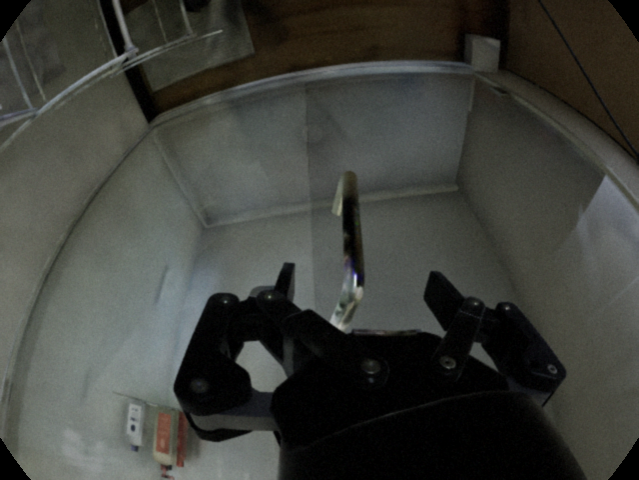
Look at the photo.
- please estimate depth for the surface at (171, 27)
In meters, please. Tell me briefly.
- Close to 0.733 m.
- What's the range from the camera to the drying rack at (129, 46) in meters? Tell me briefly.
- I'd say 0.321 m.
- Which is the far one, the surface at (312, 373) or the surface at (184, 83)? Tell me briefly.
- I'd go with the surface at (184, 83).
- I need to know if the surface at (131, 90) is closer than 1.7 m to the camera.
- Yep.
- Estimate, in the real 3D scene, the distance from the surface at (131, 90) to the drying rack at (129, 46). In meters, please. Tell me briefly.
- The distance is about 0.761 m.
